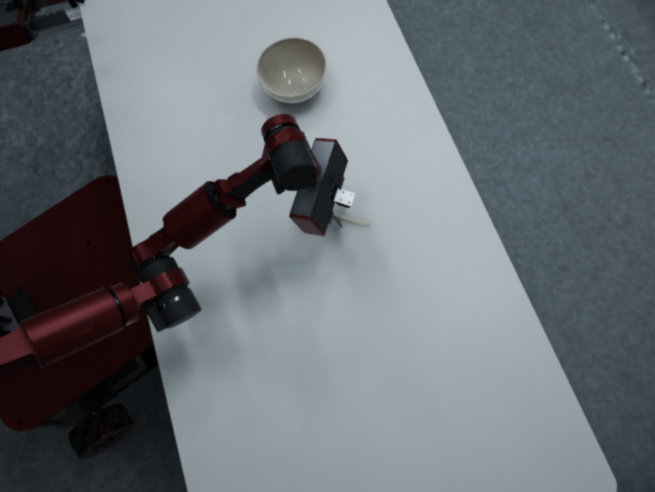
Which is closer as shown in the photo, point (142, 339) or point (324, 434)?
point (324, 434)

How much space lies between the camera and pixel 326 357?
97.3 cm

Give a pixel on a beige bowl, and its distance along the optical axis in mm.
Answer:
[292,75], 1168 mm

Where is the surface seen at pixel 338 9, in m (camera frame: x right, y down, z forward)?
(0.025, -0.559, 1.223)

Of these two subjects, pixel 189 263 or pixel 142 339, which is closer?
pixel 189 263

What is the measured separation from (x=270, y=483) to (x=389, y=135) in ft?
2.372

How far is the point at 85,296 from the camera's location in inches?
30.80

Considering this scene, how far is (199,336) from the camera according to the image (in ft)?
3.290

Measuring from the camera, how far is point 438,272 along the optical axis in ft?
3.308

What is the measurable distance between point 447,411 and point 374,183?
46.7 centimetres

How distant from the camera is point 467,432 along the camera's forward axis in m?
0.914

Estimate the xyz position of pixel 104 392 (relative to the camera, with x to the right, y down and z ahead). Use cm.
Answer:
(-66.4, 43.5, 153.9)

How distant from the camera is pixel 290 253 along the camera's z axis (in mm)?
1042

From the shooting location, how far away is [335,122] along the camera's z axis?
1129 millimetres

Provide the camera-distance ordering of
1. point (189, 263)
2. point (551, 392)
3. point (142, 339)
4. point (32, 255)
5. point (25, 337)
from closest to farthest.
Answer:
point (25, 337)
point (551, 392)
point (189, 263)
point (142, 339)
point (32, 255)

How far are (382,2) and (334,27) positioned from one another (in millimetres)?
131

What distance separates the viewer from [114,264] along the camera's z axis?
1.470 meters

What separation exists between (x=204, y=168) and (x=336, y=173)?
333mm
